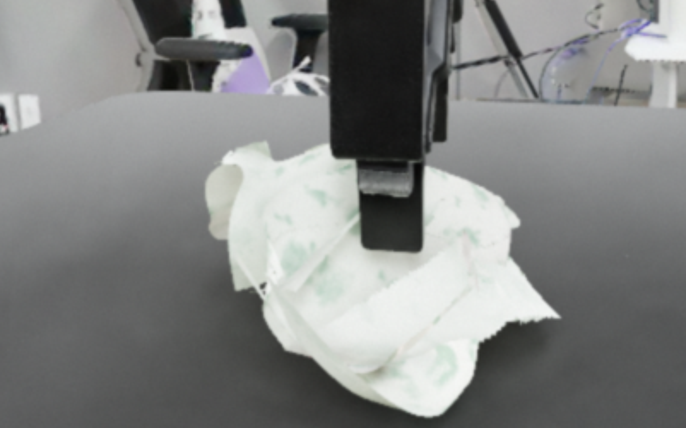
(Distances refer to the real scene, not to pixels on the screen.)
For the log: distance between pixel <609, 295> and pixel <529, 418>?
~106 mm
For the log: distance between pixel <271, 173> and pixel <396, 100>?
~101 mm
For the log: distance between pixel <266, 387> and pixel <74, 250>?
~176 mm
